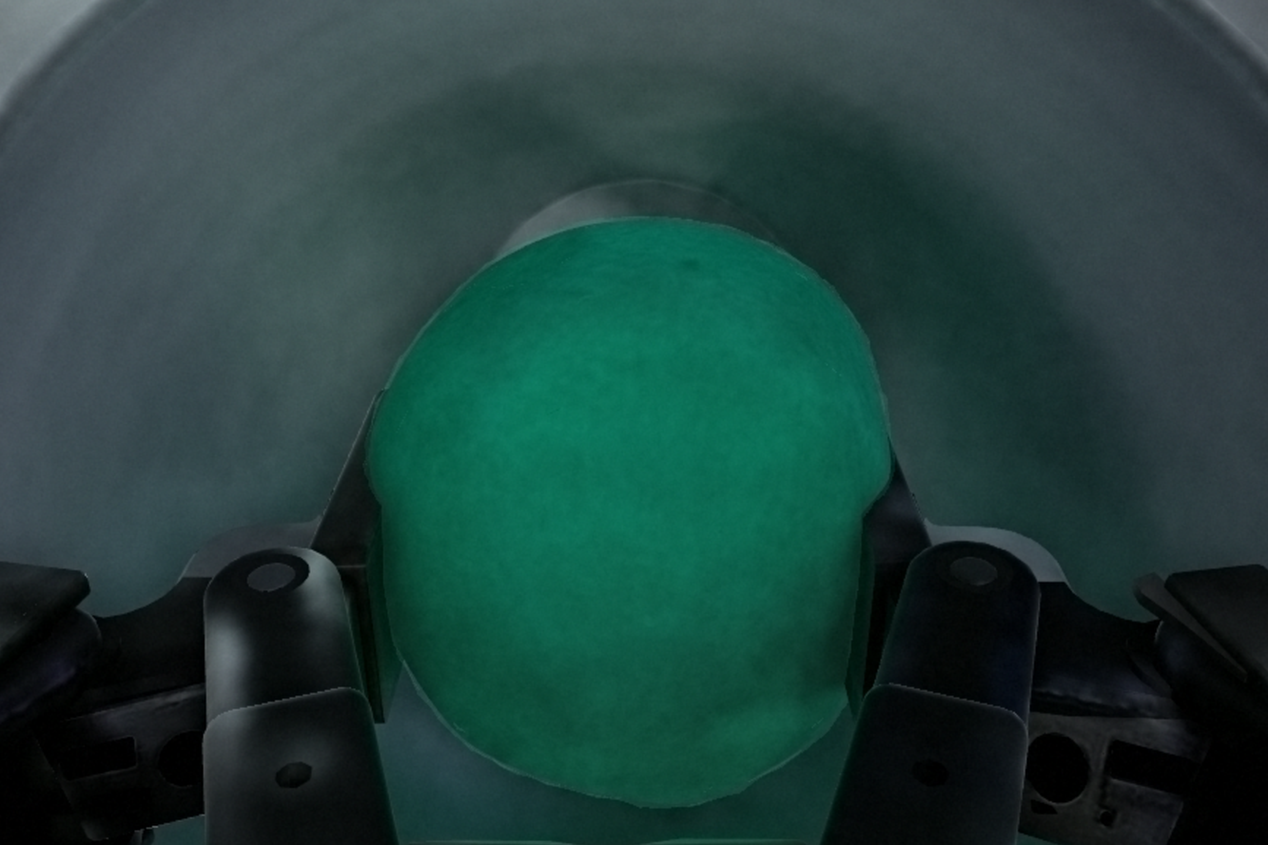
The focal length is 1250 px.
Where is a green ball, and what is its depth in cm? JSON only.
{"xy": [593, 373], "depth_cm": 11.9}
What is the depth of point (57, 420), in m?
0.14
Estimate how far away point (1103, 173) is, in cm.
13.9
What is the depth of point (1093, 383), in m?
0.16
